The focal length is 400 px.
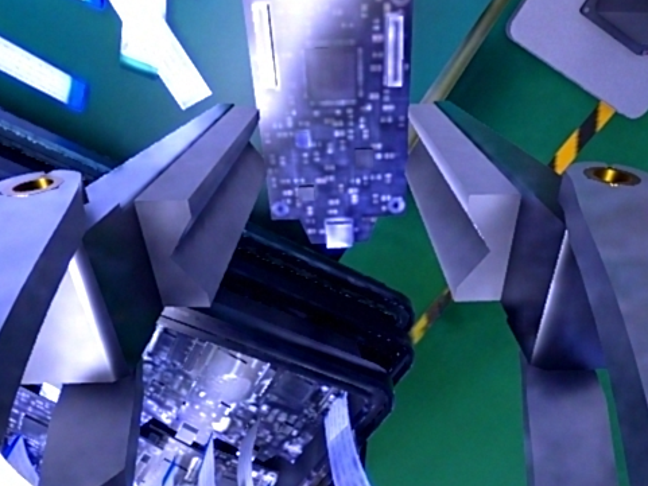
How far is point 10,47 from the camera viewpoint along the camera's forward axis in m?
0.18

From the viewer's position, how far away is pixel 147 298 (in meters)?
0.06

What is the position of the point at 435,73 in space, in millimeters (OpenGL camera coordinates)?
(53, 80, -181)

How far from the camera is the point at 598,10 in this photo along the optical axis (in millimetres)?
800

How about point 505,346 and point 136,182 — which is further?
point 505,346

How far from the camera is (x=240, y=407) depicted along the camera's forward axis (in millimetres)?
179

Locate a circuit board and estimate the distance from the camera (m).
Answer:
[342, 159], 0.114 m

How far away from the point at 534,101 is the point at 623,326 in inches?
45.07

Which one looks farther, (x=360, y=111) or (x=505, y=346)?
(x=505, y=346)

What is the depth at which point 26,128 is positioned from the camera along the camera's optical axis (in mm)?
175

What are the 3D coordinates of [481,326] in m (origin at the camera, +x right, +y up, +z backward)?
(0.544, -0.281, -1.368)

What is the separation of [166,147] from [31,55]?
0.531ft

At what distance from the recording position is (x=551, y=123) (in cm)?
100.0

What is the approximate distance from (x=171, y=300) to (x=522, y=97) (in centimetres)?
111.6

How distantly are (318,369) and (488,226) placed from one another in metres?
0.10

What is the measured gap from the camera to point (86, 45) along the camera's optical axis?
185mm

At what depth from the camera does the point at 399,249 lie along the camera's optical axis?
4.021 ft

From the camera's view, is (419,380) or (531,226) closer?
(531,226)
